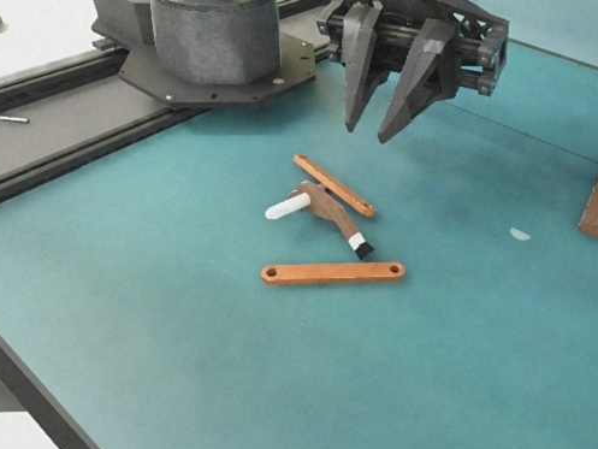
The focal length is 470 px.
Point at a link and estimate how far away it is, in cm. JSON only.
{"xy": [338, 276], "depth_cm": 34.0}
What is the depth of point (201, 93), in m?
0.466
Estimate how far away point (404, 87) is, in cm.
34.5
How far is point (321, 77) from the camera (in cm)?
57.9
